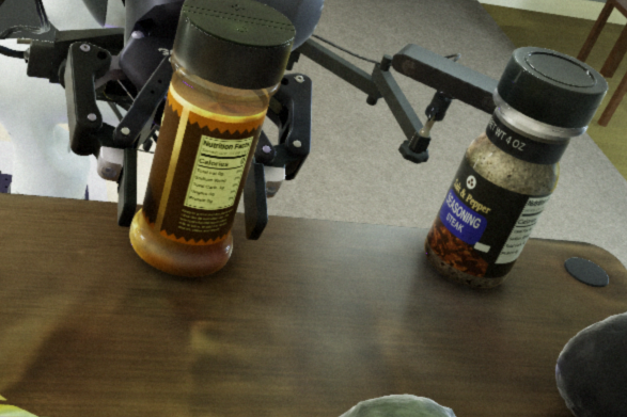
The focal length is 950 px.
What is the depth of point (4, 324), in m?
0.451
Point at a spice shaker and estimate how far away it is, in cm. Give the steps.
Location: (173, 207)
Edge pixels: (152, 158), (245, 182)
Apparent size = √((245 - 152)² + (182 - 158)²) = 96 px
Physical size ≈ 4.9 cm
Depth = focal length · physical size / apparent size = 950 · 4.9 / 96 = 48.5 cm
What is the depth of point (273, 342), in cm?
48.2
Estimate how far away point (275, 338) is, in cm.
48.5
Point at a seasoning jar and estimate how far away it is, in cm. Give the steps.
Location: (487, 197)
Edge pixels: (456, 172), (542, 212)
Apparent size = √((542 - 456)² + (212 - 172)²) = 95 px
Physical size ≈ 5.2 cm
Depth = focal length · physical size / apparent size = 950 · 5.2 / 95 = 52.0 cm
